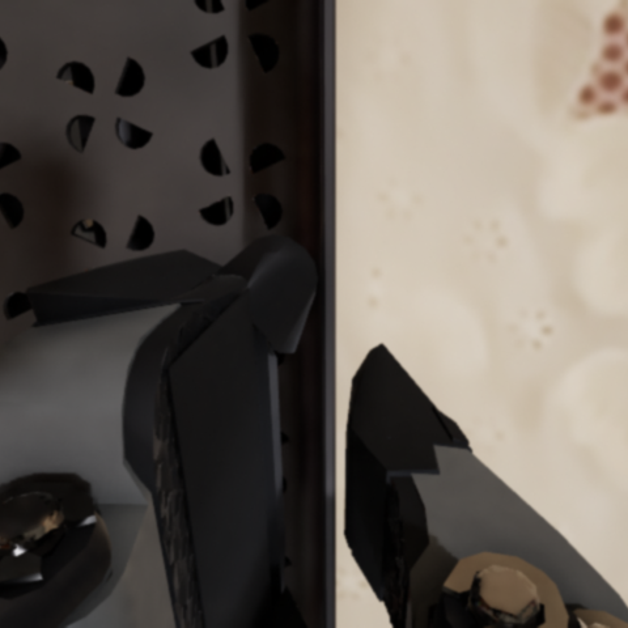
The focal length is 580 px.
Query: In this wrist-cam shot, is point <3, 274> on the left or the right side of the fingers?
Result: In the photo, point <3, 274> is found to the left of the gripper.
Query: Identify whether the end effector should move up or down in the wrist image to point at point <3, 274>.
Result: The gripper, to aim squarely at point <3, 274>, must move in the image up.
